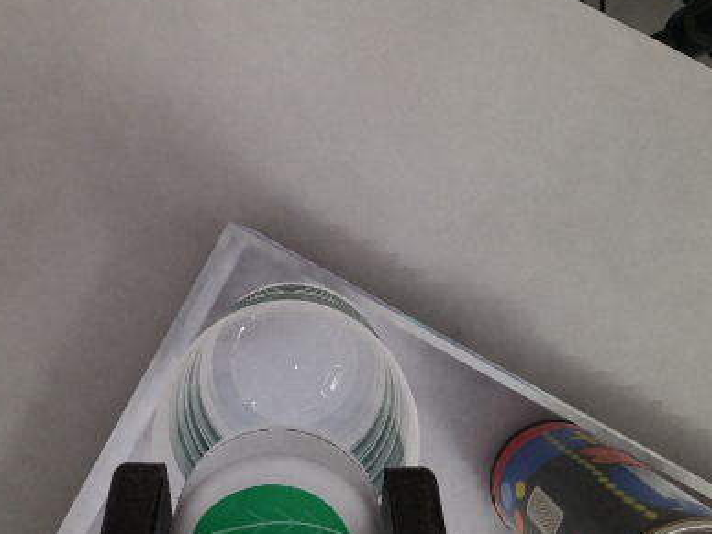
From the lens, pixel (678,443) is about 36.5 cm away.
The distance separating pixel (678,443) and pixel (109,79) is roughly 28.2 cm.
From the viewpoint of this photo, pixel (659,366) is 36.4 cm away.
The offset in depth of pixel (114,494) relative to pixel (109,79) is -23.1 cm.
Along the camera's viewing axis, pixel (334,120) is 35.2 cm out.
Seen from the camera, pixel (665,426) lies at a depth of 36.5 cm.
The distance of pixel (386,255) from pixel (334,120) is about 6.0 cm.
